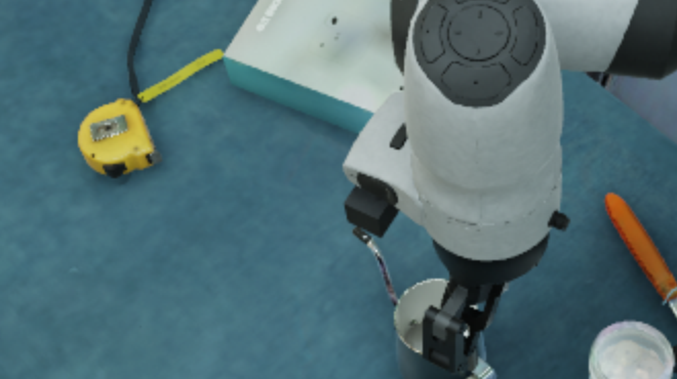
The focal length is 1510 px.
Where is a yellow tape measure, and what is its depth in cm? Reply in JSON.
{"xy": [115, 152], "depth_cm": 131.6}
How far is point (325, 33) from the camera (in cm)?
132.6
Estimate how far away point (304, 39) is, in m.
1.326
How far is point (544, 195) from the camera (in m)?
0.867
